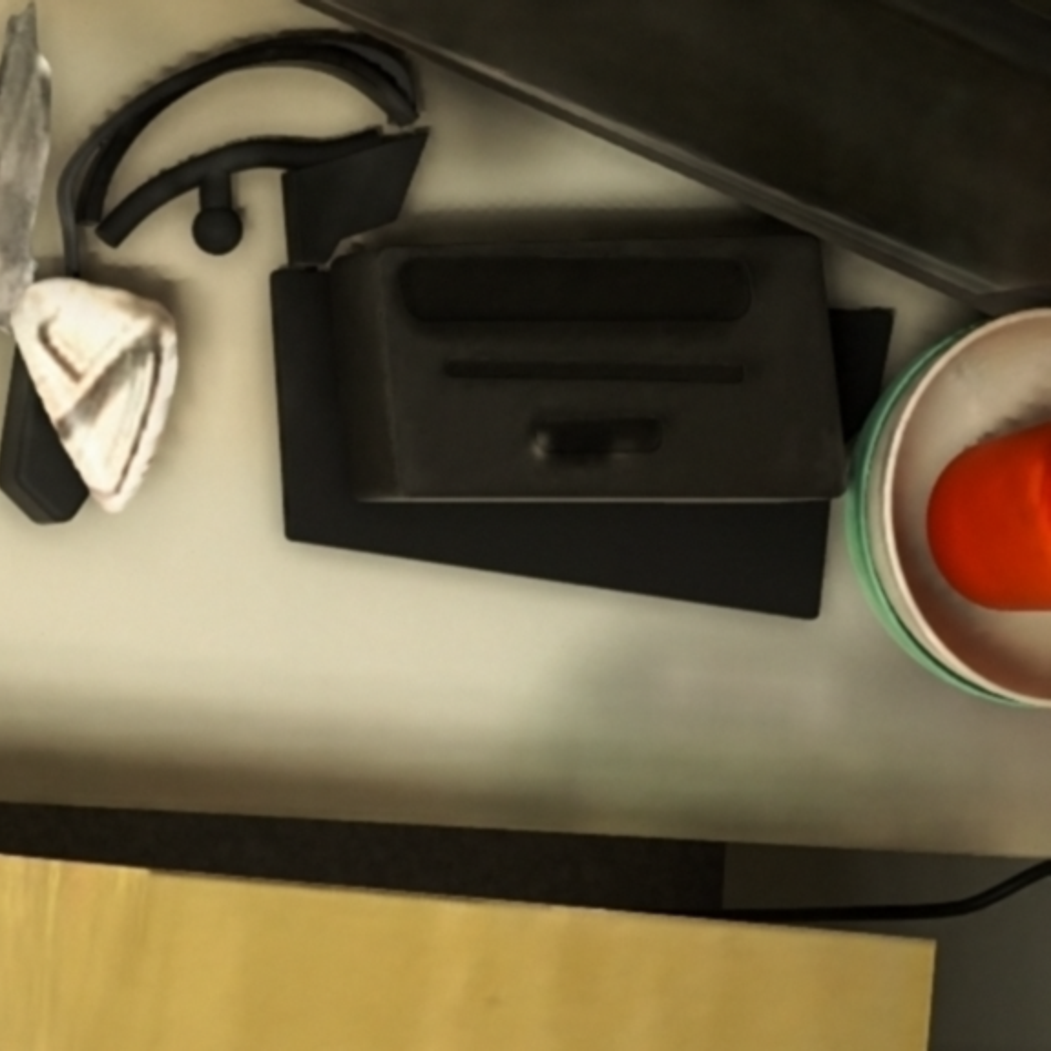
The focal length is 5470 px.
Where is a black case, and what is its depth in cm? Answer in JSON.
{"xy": [725, 400], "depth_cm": 203.2}
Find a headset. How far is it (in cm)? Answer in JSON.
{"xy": [334, 196], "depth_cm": 202.9}
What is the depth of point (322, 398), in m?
2.03
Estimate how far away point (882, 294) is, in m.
2.12
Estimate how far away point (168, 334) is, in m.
1.97
